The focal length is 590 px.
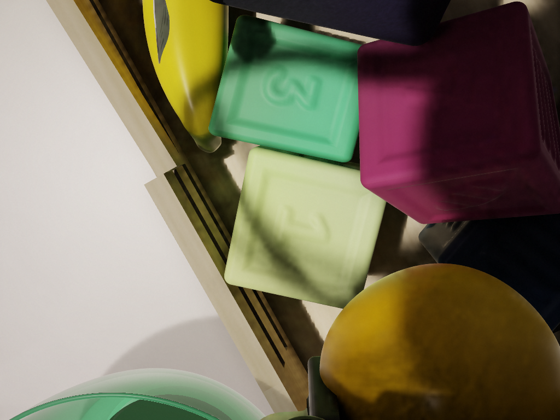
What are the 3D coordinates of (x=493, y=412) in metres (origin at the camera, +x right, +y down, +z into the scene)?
(0.044, 0.041, 0.121)

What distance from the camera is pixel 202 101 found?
0.737 feet

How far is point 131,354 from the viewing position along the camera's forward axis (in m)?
0.29

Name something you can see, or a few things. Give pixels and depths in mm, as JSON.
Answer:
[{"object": "magenta cube", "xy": [453, 136], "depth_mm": 175}, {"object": "green cube", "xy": [296, 109], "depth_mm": 216}]

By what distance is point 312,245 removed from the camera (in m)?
0.22

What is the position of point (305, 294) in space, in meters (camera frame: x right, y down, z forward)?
(0.010, 0.032, 0.222)

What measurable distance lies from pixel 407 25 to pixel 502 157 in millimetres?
48

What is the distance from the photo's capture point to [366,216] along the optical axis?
0.22 metres

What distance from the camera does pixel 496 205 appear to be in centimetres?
19.9

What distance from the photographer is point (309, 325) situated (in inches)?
10.97

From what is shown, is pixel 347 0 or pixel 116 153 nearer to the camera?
pixel 347 0

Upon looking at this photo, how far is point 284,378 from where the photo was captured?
24.0 cm

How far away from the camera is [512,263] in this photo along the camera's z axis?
0.22 meters

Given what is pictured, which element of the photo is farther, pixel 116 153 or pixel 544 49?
pixel 116 153

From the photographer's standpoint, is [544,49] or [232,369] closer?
[544,49]

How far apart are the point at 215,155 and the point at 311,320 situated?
8.9 cm

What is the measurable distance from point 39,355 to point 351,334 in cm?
21.2

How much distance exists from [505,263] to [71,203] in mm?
195
